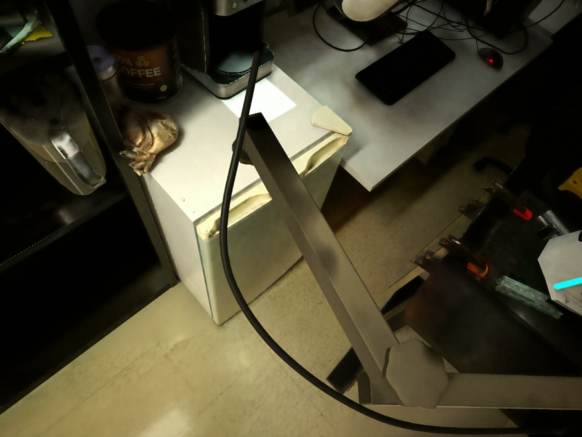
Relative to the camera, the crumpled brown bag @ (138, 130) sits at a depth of 0.8 m.
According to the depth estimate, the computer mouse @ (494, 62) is 1.4 m from the camera.
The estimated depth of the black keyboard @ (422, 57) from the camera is 1.4 m.
